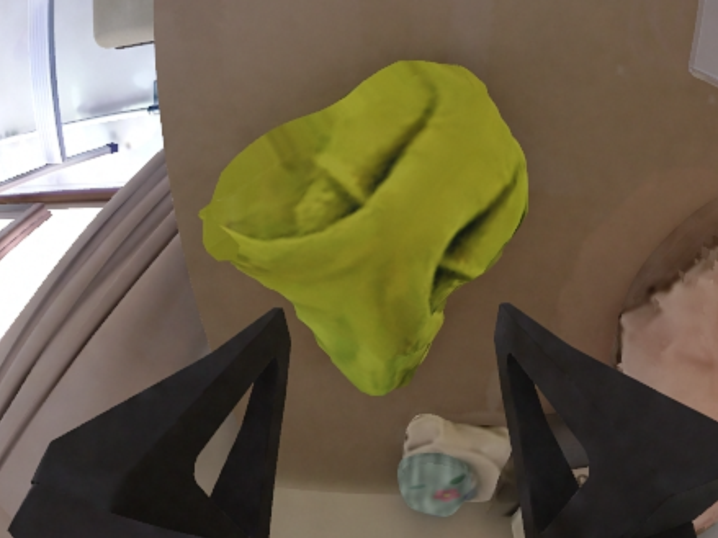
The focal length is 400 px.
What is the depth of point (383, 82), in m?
0.137
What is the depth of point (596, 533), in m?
0.049
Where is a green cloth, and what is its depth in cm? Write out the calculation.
Location: (372, 277)
Opposite edges: (292, 303), (487, 88)
Size in the image = √((487 - 292)² + (303 - 88)²) = 290 px
Actual size ≈ 11.4 cm
Depth = focal length × actual size / size in the image = 400 × 11.4 / 290 = 15.7 cm
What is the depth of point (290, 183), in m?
0.126
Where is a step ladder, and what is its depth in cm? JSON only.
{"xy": [44, 72], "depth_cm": 60.5}
